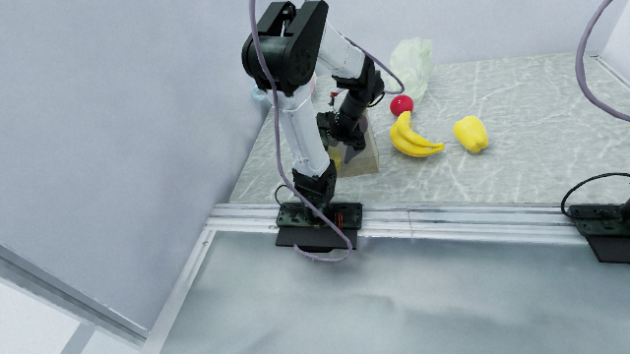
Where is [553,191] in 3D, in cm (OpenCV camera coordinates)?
(52.6, 3.1, 63.6)

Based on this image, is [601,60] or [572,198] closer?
[572,198]

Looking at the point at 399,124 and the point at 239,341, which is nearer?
the point at 239,341

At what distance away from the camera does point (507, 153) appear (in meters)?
0.74

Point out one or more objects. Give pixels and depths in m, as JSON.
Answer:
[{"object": "yellow fake bell pepper", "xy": [472, 142], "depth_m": 0.727}, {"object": "yellow fake bananas", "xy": [406, 142], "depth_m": 0.759}]

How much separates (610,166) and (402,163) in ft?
1.49

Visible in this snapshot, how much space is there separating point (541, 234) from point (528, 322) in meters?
0.19

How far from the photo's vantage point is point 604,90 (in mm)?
848

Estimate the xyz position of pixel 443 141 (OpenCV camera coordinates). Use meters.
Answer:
(0.362, -0.101, 0.814)

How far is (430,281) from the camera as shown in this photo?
21.24 inches

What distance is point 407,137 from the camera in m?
0.75

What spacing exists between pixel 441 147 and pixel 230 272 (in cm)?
59.9

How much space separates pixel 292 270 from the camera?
1.984ft

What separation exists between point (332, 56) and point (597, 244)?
589 millimetres

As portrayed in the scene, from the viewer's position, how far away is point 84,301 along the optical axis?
1.562ft

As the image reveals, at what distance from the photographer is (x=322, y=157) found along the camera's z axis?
0.56 meters

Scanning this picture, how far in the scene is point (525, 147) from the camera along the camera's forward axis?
2.434 feet

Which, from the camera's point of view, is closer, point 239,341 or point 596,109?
point 239,341
